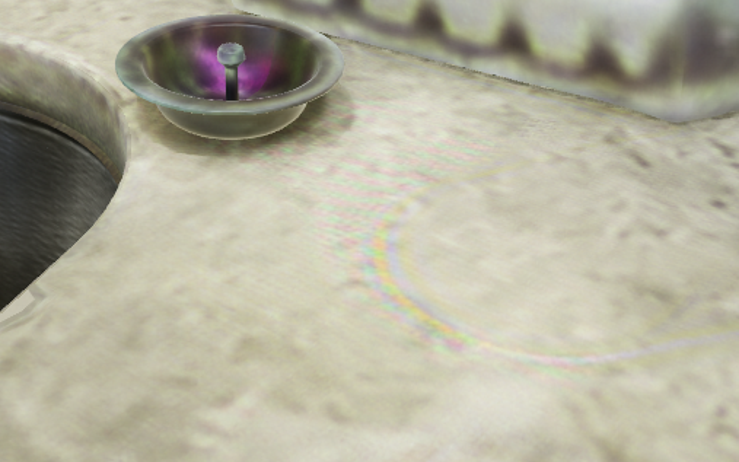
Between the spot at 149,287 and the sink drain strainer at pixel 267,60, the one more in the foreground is the spot at 149,287.
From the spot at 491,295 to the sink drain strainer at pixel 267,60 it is 10.5 centimeters.
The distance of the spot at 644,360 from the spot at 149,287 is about 9.7 centimeters.
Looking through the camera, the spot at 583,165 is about 26.2 centimeters away.
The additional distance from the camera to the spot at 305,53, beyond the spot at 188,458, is 10.3 centimeters.
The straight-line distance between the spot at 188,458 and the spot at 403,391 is 4.0 centimeters.
